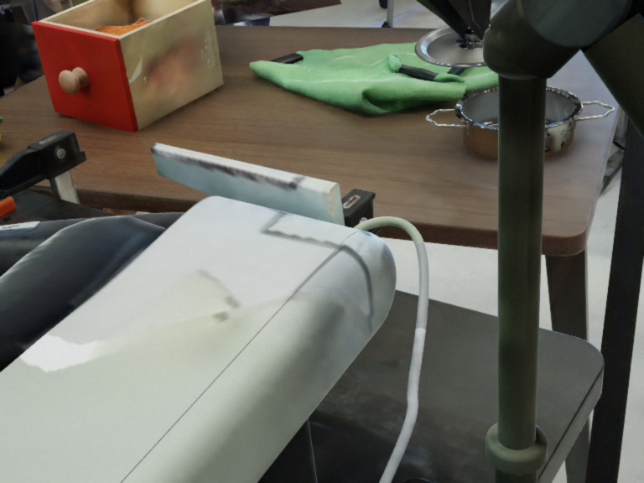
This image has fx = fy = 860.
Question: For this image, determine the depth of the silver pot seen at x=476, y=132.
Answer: 26.5 inches from the camera.

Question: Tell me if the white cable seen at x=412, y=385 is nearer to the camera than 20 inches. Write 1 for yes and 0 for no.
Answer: 1

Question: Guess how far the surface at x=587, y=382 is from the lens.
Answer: Estimated at 16.3 inches.

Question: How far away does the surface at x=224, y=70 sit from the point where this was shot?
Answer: 37.0 inches.

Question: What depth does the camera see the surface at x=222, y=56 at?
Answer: Around 38.8 inches.

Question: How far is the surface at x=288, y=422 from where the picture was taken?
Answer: Estimated at 10.1 inches.

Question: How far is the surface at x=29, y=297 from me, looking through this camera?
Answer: Roughly 11.9 inches.

